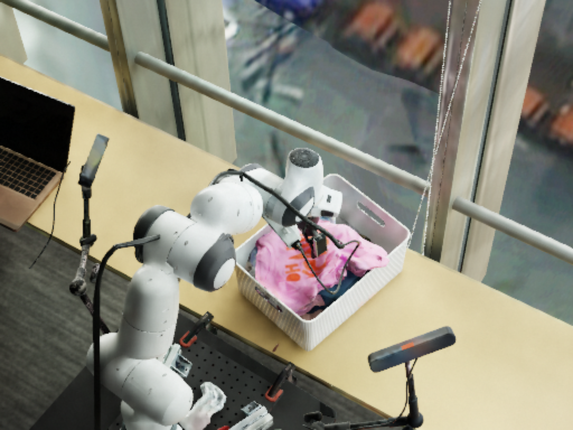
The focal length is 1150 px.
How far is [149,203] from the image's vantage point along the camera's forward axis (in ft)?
10.450

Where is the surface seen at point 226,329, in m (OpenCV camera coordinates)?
(-0.154, 0.295, 2.951)

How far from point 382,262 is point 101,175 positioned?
889mm

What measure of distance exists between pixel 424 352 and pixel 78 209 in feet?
4.200

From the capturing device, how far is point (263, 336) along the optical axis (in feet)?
9.617

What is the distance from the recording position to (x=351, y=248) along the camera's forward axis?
9.407ft

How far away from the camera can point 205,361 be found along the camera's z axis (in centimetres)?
287.5

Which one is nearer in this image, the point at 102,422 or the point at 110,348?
the point at 110,348

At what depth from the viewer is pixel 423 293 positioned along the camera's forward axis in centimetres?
299.4

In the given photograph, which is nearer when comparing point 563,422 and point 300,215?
point 300,215

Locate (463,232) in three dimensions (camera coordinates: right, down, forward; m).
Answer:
(0.501, 0.049, 3.240)

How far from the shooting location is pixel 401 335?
9.594ft

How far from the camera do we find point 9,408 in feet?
12.001

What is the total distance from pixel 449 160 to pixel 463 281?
39.7 centimetres

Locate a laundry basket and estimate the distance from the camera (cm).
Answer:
(392, 236), 299.3 cm

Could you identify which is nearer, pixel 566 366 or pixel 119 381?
pixel 119 381

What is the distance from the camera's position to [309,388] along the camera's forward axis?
3.675 metres

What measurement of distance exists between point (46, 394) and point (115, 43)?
119.8 cm
